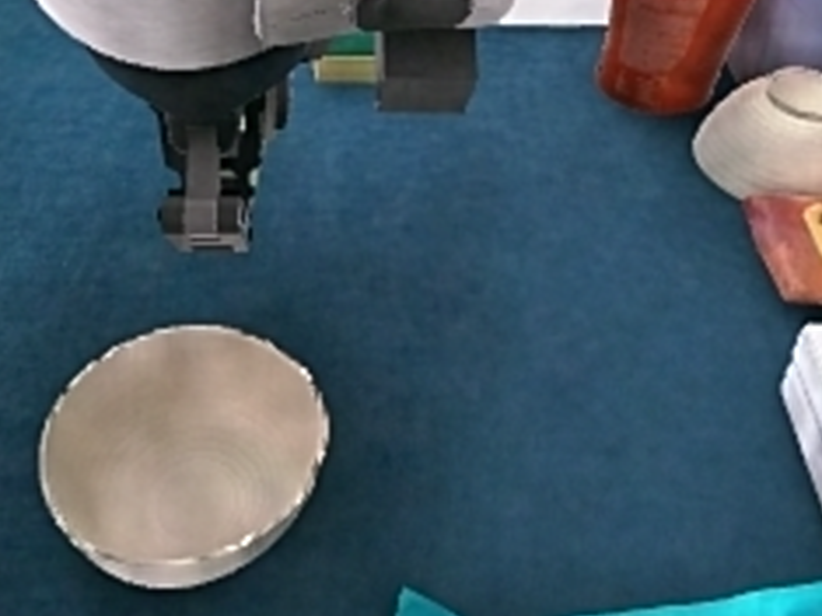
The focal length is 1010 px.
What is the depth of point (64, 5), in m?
0.237
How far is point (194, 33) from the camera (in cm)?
23.8
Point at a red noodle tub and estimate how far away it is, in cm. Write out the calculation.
Position in the image: (638, 64)
Edge pixels: (605, 31), (730, 52)
Apparent size = √((730 − 605)² + (52 − 31)²) = 127 px
Actual size ≈ 8.5 cm
Depth = focal length × actual size ÷ apparent size = 1010 × 8.5 ÷ 127 = 67.6 cm
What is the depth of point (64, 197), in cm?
60.5
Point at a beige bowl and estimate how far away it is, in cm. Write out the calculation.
Position in the image: (120, 442)
Edge pixels: (82, 552), (282, 352)
Apparent size = √((282 − 82)² + (552 − 352)²) = 283 px
Actual size ≈ 11.5 cm
Depth = focal length × actual size ÷ apparent size = 1010 × 11.5 ÷ 283 = 41.0 cm
